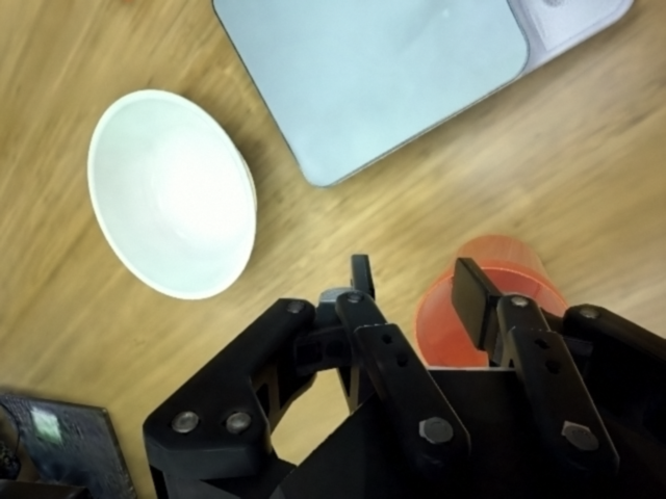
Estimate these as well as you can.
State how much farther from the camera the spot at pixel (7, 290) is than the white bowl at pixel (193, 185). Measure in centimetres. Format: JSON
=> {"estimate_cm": 17.0}
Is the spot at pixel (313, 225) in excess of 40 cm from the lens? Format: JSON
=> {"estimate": false}
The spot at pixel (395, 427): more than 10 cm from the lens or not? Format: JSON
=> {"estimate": false}
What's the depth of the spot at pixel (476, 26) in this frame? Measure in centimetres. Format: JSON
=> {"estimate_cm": 20.5}
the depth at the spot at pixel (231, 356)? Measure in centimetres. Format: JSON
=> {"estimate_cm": 9.6}
